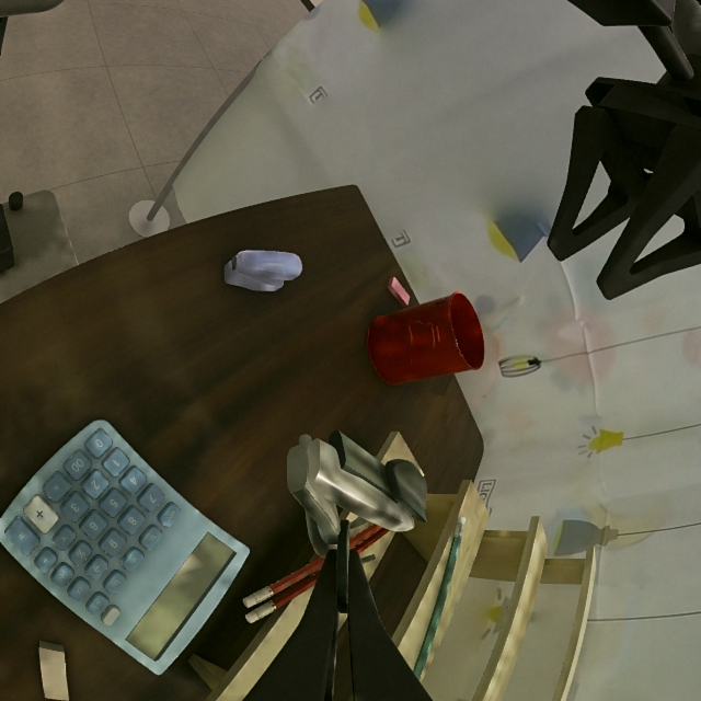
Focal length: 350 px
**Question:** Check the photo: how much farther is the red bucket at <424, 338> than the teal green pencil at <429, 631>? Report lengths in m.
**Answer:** 0.164 metres.

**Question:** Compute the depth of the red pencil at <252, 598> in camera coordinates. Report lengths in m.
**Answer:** 0.184 metres.

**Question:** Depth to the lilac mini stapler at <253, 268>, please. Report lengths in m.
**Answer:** 0.295 metres.

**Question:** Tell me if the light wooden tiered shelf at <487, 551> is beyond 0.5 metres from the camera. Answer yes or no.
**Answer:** No.

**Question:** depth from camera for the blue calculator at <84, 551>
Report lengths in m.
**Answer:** 0.153 metres.

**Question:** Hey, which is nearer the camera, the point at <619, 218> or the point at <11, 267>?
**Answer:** The point at <619, 218>.

